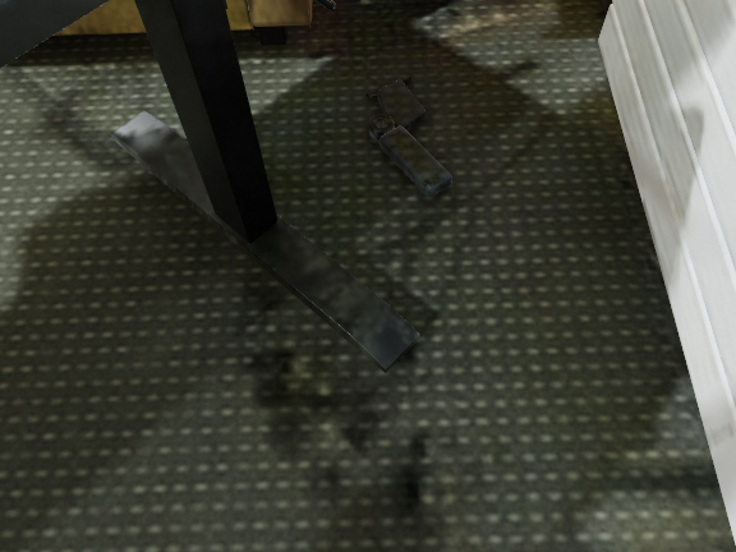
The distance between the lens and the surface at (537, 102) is 1228mm.
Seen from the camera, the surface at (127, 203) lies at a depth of 1141mm.
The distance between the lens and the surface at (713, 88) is 713mm.
